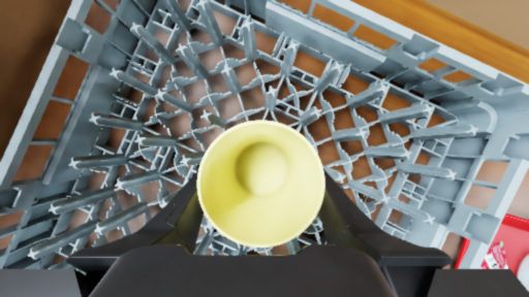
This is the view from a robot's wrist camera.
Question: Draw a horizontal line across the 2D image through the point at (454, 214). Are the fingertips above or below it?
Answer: above

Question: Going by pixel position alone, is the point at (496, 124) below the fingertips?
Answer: no

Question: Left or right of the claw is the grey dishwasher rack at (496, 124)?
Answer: right

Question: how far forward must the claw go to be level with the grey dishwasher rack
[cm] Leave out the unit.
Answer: 10.5

